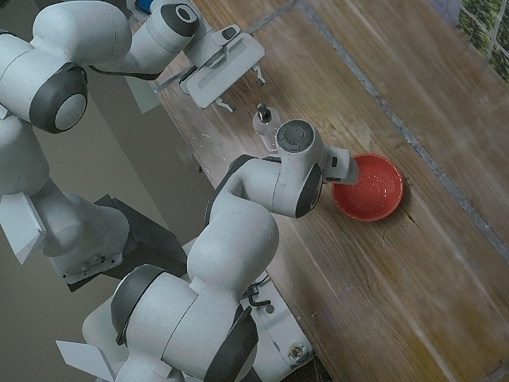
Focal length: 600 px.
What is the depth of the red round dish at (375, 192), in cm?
141.7
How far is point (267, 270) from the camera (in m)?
1.44
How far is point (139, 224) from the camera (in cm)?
164.0
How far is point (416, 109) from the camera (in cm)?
147.7
